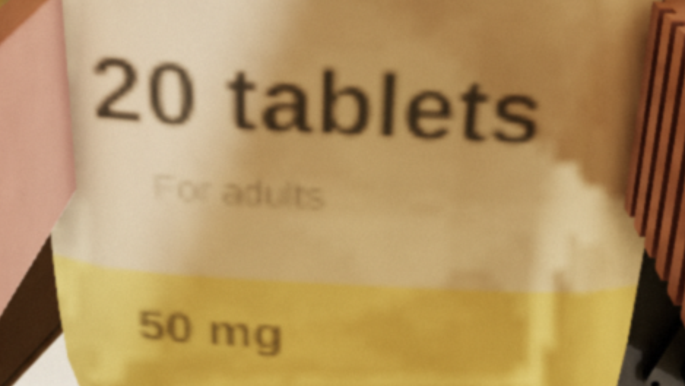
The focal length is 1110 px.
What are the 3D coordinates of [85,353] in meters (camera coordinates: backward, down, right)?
(-0.112, 0.016, -0.026)

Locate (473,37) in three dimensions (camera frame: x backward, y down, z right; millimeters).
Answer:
(-96, -13, 11)

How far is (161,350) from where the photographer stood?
0.359 ft

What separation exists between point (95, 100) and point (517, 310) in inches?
1.75

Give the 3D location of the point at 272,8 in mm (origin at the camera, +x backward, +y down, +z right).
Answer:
(-95, -16, -6)

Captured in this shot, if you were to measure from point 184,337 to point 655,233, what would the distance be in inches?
1.79

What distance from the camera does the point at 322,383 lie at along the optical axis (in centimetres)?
11.1

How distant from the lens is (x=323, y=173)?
101 millimetres

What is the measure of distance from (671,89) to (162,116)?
43mm

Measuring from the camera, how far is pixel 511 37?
0.096 metres

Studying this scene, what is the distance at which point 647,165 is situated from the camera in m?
0.096

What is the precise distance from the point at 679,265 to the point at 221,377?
0.155ft

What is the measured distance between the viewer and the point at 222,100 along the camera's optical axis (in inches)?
3.86

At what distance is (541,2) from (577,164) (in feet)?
0.052

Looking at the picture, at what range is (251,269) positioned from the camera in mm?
105

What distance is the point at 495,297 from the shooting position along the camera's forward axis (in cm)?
10.7

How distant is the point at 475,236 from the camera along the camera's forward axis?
0.340 ft

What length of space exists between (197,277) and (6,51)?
32 mm
